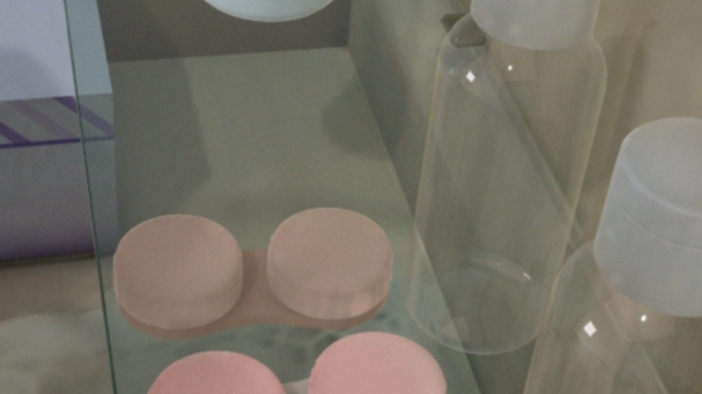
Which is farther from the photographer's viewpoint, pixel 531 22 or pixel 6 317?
pixel 6 317

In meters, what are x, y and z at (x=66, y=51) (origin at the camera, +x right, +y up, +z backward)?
(-0.088, 0.045, -0.394)

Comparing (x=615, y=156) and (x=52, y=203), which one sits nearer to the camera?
(x=615, y=156)

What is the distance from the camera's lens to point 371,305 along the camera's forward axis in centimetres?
26.6

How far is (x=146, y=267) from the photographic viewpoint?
259mm

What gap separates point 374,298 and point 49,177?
0.539 feet

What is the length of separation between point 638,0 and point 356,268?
0.081 m

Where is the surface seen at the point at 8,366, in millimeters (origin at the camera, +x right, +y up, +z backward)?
(-102, -51, -378)

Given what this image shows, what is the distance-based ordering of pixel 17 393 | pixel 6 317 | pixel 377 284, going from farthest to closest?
pixel 6 317, pixel 17 393, pixel 377 284

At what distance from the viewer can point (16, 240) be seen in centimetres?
40.8

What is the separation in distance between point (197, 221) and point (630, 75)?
0.098 meters

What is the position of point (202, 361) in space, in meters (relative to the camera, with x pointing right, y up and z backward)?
(-0.028, -0.031, -0.241)

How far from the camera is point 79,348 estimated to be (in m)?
0.385

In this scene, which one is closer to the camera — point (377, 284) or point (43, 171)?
point (377, 284)

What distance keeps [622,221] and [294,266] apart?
0.107m

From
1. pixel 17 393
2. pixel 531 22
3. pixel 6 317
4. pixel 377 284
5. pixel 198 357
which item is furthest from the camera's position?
pixel 6 317

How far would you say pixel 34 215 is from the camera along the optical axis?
403 millimetres

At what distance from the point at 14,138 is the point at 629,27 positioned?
0.650 feet

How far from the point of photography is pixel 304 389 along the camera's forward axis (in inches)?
9.82

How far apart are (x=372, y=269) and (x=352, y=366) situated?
28 mm

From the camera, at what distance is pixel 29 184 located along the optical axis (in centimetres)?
39.4

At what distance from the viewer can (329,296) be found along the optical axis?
0.260 m

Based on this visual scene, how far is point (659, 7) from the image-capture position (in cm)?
25.2
